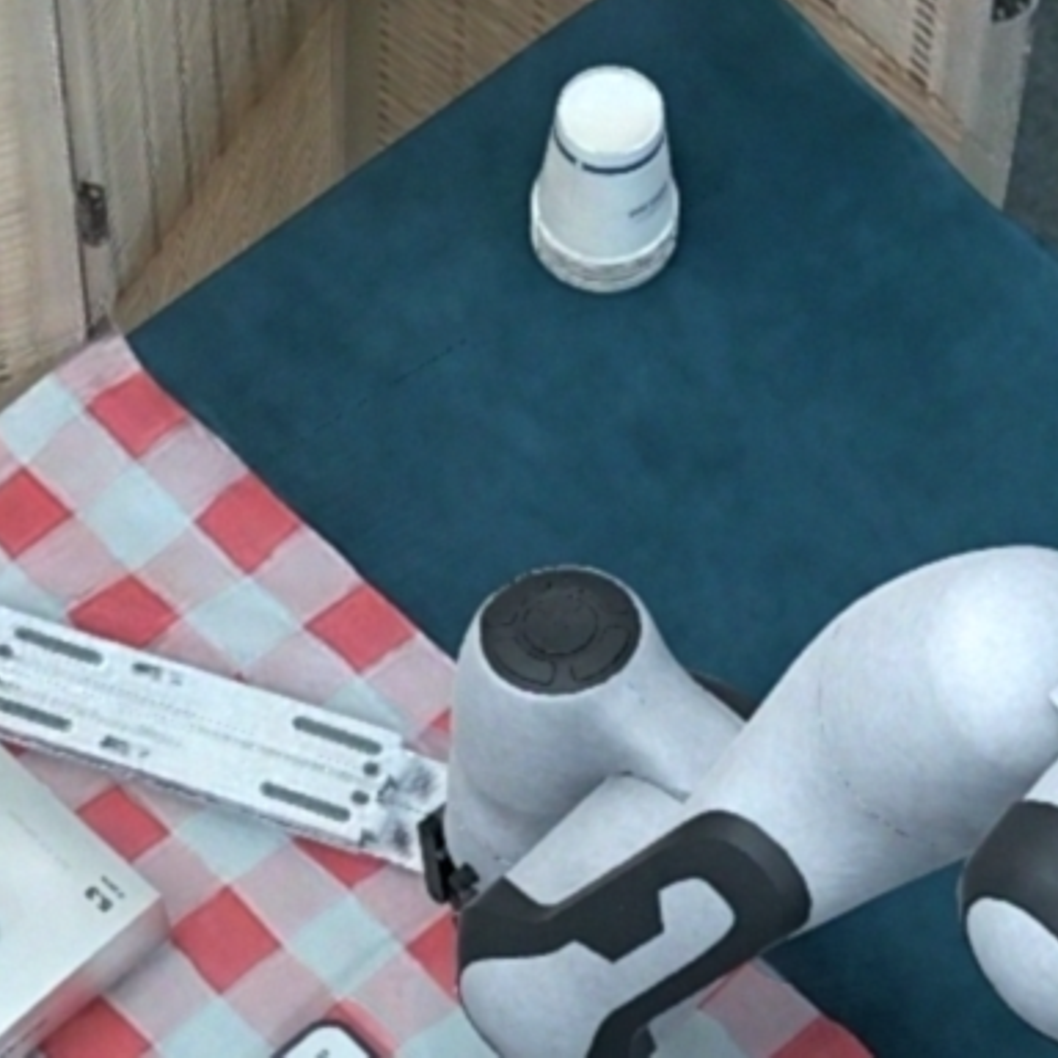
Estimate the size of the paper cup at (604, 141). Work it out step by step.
Physical size ≈ 10.4 cm
Edges: (604, 66), (604, 263)
Size in pixels = 263 − 66 = 197 px
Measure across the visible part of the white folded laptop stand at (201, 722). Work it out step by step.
Physical size ≈ 6.3 cm
Edges: (178, 795), (217, 675)
Size in pixels = √((217 − 178)² + (795 − 675)²) = 126 px
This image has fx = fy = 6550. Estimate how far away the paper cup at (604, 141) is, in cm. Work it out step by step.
Depth = focal length × physical size ÷ size in pixels = 6550 × 10.4 ÷ 197 = 345.8 cm
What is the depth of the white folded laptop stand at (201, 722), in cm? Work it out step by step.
Depth = focal length × physical size ÷ size in pixels = 6550 × 6.3 ÷ 126 = 327.5 cm
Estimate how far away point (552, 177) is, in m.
3.284
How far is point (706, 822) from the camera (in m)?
2.601
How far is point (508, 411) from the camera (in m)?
3.292
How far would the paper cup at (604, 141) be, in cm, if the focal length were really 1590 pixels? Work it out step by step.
Depth = focal length × physical size ÷ size in pixels = 1590 × 10.4 ÷ 197 = 83.9 cm
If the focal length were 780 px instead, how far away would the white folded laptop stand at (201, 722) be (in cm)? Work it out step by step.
Depth = focal length × physical size ÷ size in pixels = 780 × 6.3 ÷ 126 = 39.0 cm
